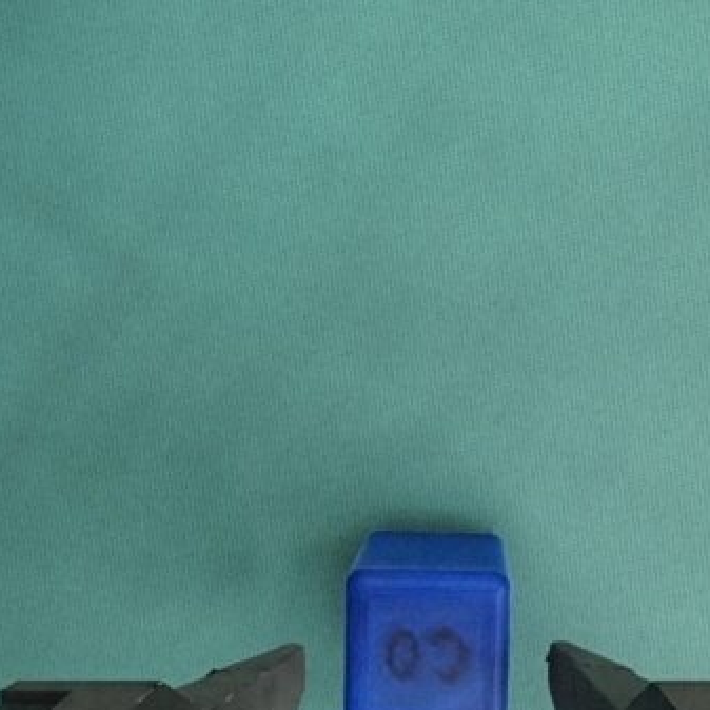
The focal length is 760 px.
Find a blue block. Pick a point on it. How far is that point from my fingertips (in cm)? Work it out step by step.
Where the fingertips would meet: pixel (426, 669), depth ≈ 18.8 cm
Blue block: pixel (399, 635), depth ≈ 18.4 cm
Forward = object depth - fingertip depth = 18.4 - 18.8 = -0.4 cm
Right of the fingertips ≈ -0.6 cm
Down from the fingertips ≈ -1.0 cm
Total distance = sqrt(forward^2 + right^2 + down^2) = sqrt((-0.4)^2 + (-0.6)^2 + (-1.0)^2) = 1.2 cm
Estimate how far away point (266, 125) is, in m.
0.218
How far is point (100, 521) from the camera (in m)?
0.225
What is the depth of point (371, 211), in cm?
21.9
